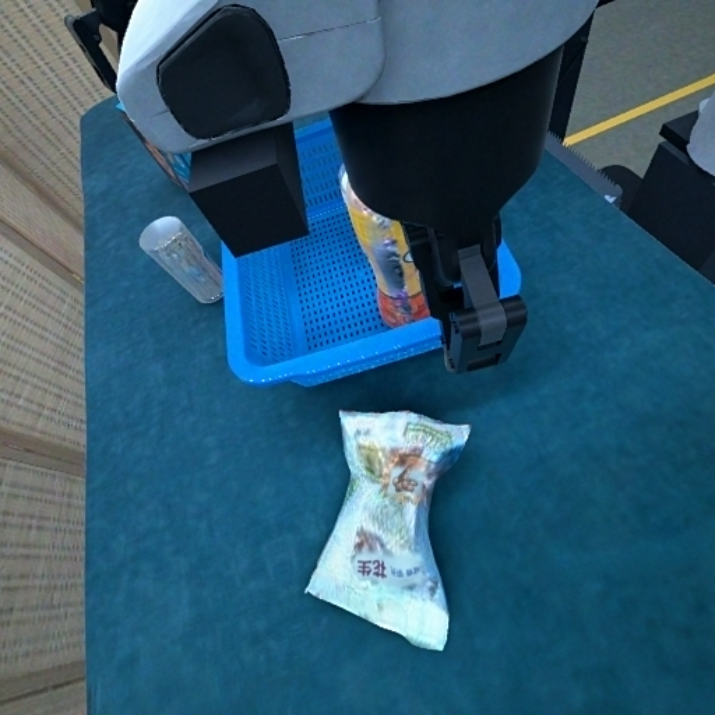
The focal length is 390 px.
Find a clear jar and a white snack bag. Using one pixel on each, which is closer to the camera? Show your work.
Clear jar: pixel (197, 273), depth: about 50.0 cm
White snack bag: pixel (393, 496), depth: about 31.2 cm
Comparison: 31.2 < 50.0
Closer to the camera: white snack bag
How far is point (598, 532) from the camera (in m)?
0.322
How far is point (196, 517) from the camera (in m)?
0.407
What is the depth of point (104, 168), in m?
0.801
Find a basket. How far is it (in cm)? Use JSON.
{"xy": [253, 365], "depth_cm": 35.4}
